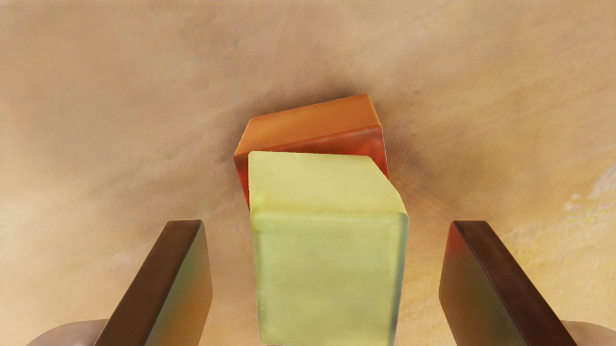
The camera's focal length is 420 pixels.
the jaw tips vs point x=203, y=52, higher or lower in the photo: lower
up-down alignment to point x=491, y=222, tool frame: down by 22 mm
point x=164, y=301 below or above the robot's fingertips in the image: below
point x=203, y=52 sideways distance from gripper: left by 33 mm
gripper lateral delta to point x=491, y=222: right by 59 mm
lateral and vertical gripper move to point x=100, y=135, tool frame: left by 68 mm, up by 10 mm
